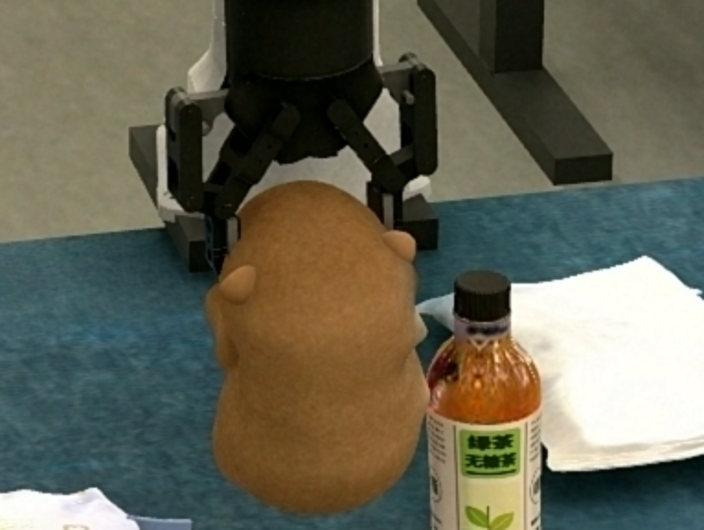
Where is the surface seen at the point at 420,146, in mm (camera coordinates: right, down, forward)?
(35, -61, 2184)

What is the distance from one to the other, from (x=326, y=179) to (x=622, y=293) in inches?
9.25

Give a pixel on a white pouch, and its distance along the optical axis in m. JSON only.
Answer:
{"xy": [629, 341], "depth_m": 2.636}

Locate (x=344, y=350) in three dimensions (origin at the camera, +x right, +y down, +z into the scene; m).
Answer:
(-0.004, 0.043, 2.160)

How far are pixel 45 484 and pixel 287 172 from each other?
0.358 m

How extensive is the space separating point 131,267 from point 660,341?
393mm

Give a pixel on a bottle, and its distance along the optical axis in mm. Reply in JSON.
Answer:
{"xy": [476, 374], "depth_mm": 2303}

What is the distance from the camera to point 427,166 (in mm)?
2189

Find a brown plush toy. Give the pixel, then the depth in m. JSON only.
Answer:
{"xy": [307, 291], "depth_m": 2.151}

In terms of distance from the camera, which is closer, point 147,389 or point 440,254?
point 147,389

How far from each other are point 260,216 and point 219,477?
41.7cm

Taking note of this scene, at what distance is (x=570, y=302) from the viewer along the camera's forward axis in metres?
2.678

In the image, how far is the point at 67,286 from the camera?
2.809 metres

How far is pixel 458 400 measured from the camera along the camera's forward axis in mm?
2304

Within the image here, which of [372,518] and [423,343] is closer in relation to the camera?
[372,518]

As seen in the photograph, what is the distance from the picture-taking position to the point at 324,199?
7.144 ft

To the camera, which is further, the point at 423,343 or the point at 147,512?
the point at 423,343

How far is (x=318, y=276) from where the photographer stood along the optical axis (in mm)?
2153

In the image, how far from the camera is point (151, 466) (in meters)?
2.572

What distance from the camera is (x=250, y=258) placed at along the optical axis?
216.2 centimetres
